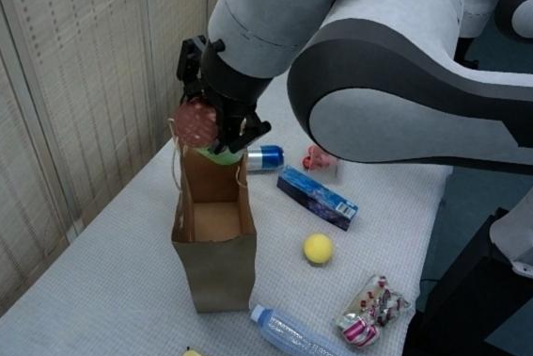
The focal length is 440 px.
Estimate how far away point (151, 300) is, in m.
0.901
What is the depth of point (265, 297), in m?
0.923
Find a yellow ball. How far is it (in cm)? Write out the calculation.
Pixel: (321, 250)
Opposite edges: (311, 235), (324, 261)
Apparent size = sqrt((324 - 311)**2 + (261 - 235)**2) = 29 px
Actual size ~ 6.2 cm
Depth = focal length * actual size / apparent size = 440 * 6.2 / 29 = 94.1 cm
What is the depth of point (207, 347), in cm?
84.3
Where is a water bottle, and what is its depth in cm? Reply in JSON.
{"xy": [305, 341], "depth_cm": 80.7}
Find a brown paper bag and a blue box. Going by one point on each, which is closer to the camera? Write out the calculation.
Brown paper bag: at (219, 246), depth ~ 70.1 cm
Blue box: at (336, 205), depth ~ 104.6 cm
Depths: 70.1 < 104.6
Closer: brown paper bag
